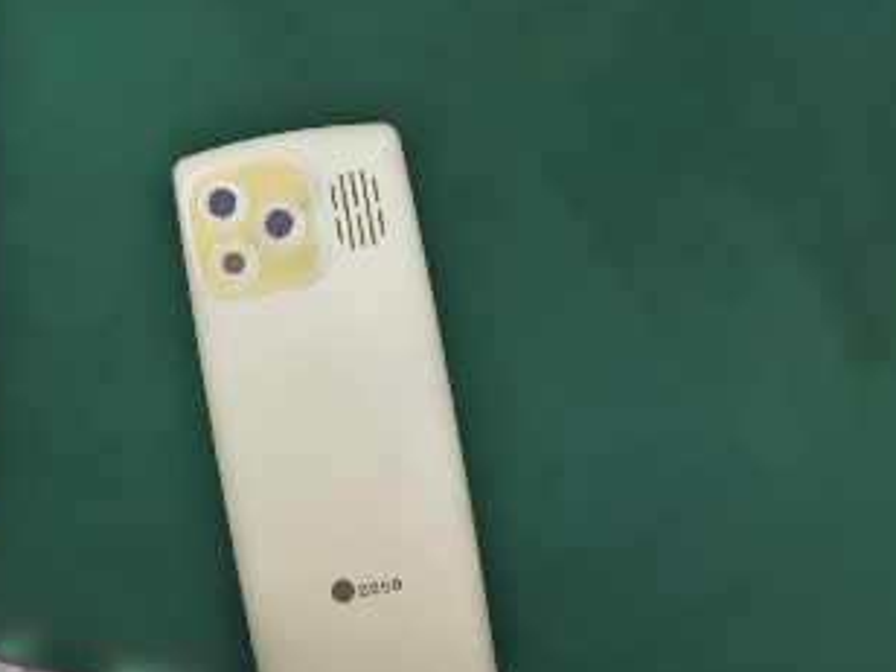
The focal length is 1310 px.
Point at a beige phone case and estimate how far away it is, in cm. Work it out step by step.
Pixel: (341, 554)
Opposite edges: (215, 446), (453, 404)
Size in the image = sqrt((453 - 215)^2 + (446 - 404)^2) = 242 px
True size: about 5.4 cm
Depth = focal length * true size / size in the image = 1310 * 5.4 / 242 = 29.2 cm
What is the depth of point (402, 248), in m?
0.290
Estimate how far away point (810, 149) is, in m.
0.300
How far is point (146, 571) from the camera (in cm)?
30.3
